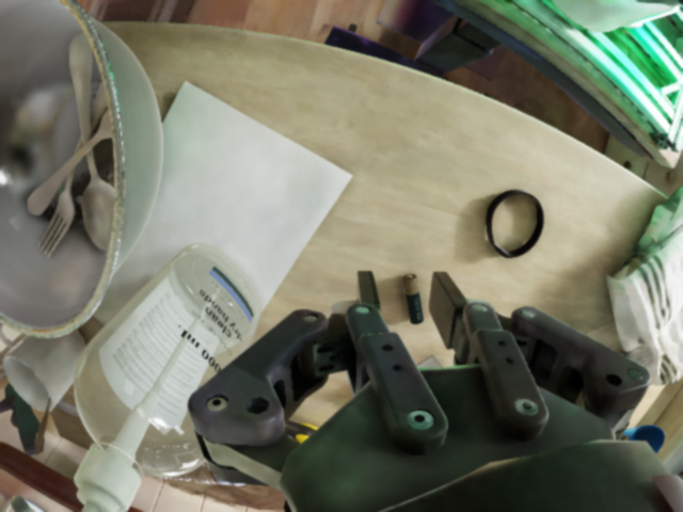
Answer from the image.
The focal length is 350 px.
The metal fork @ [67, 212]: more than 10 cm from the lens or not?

Yes.

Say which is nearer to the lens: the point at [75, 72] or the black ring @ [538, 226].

The point at [75, 72].

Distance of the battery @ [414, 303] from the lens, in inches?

12.5 in.

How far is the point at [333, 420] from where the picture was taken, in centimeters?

7.6 cm.

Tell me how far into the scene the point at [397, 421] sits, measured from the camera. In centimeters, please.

6.6 cm.

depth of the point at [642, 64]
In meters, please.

0.292 m.

